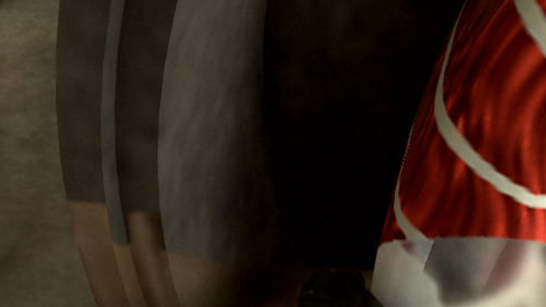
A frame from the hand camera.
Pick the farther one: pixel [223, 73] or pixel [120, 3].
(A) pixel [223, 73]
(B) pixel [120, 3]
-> A
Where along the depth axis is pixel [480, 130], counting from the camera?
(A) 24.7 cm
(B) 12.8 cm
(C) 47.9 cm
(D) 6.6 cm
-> D
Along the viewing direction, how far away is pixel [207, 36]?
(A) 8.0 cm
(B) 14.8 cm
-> A
